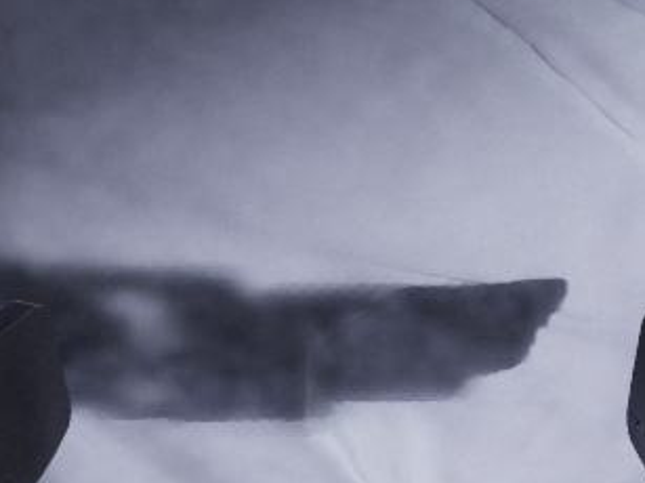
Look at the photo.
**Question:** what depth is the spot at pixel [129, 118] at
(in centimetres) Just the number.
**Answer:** 8.6

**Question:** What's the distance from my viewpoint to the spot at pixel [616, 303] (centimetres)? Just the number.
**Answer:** 10.0

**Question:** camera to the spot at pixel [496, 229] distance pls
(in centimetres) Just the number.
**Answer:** 9.2

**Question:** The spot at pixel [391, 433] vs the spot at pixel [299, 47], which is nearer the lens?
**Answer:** spot at pixel [299, 47]

